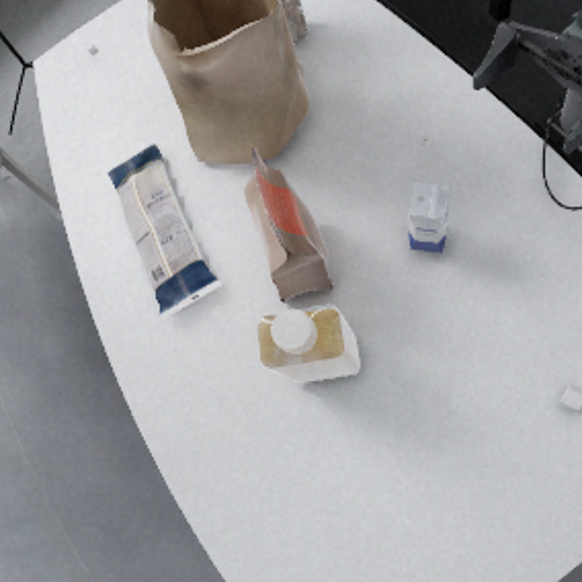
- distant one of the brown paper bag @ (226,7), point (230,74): The brown paper bag @ (226,7)
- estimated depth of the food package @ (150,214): 68 centimetres
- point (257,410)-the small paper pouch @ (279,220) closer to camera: The small paper pouch @ (279,220)
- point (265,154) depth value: 68 centimetres
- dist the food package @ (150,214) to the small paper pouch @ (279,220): 28 centimetres
